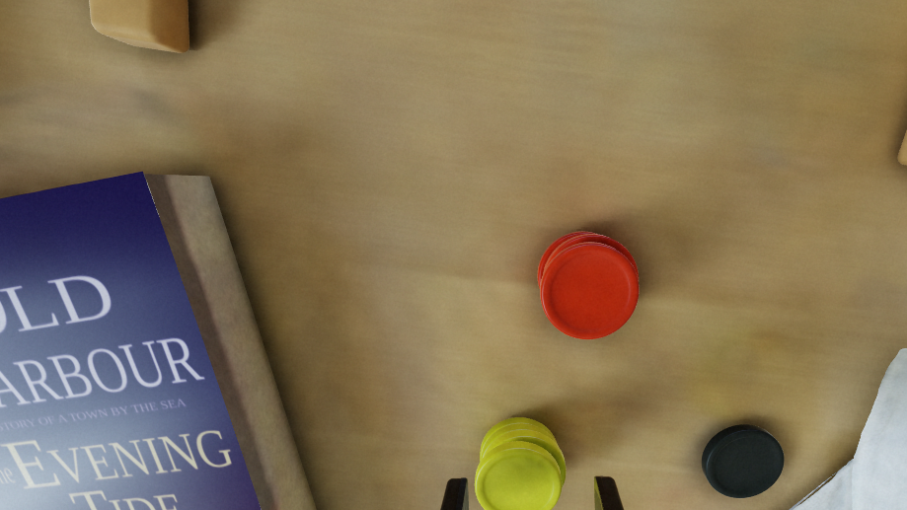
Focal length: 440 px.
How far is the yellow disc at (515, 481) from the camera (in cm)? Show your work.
Actual size ≈ 3.1 cm
Edges: (474, 481), (561, 481)
Size in pixels = 561 - 474 = 87 px
Distance from the camera = focal length × actual size / size in pixels = 440 × 3.1 / 87 = 15.7 cm
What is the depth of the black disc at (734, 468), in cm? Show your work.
Actual size ≈ 3.1 cm
Edges: (714, 489), (769, 434)
Size in pixels = √((769 - 714)² + (489 - 434)²) = 78 px
Distance from the camera = focal length × actual size / size in pixels = 440 × 3.1 / 78 = 17.5 cm
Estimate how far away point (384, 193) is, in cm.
15.7
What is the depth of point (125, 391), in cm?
14.4
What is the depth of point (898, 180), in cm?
15.6
